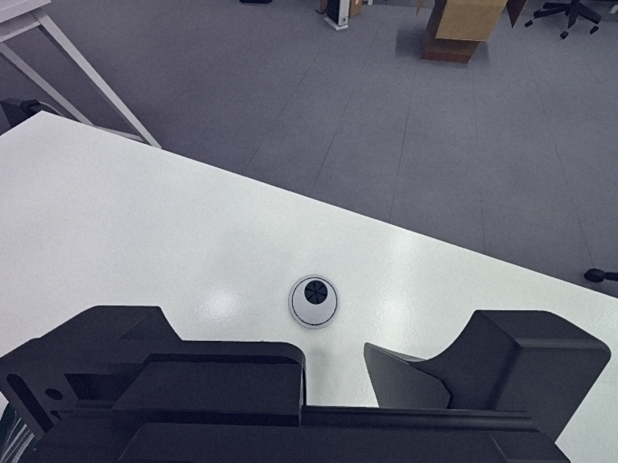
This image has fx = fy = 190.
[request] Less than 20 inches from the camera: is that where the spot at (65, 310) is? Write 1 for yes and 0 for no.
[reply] 1
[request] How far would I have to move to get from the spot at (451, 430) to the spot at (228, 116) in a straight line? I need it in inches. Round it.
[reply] Approximately 78 inches.
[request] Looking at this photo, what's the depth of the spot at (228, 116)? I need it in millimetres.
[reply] 1591 millimetres.
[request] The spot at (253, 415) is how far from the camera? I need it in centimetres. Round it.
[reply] 3 centimetres.
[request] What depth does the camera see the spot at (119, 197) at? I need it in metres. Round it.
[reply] I'd say 0.30 metres.
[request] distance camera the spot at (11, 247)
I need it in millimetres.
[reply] Looks like 262 millimetres.
